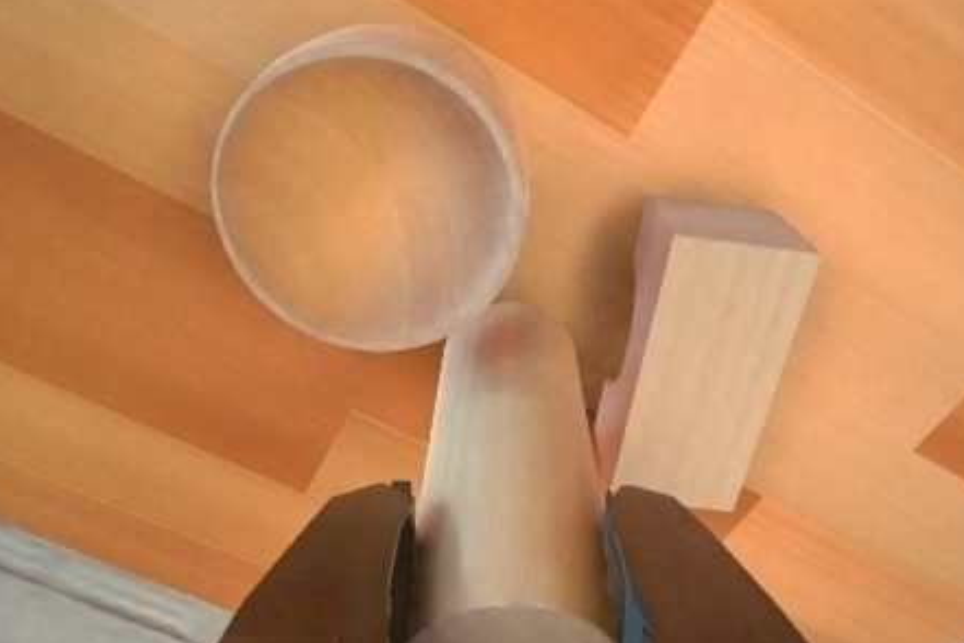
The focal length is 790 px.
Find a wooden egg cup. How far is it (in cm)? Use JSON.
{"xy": [324, 228], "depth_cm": 13.4}
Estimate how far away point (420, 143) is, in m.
0.130
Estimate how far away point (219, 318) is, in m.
0.186
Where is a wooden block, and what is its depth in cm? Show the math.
Position in the image: (698, 414)
Edge pixels: (629, 337), (782, 372)
Size in pixels = √((782 − 629)² + (372 − 337)²) = 157 px
Real size ≈ 3.1 cm
Distance = focal length × real size ÷ size in pixels = 790 × 3.1 ÷ 157 = 15.6 cm
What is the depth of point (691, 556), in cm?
9.4
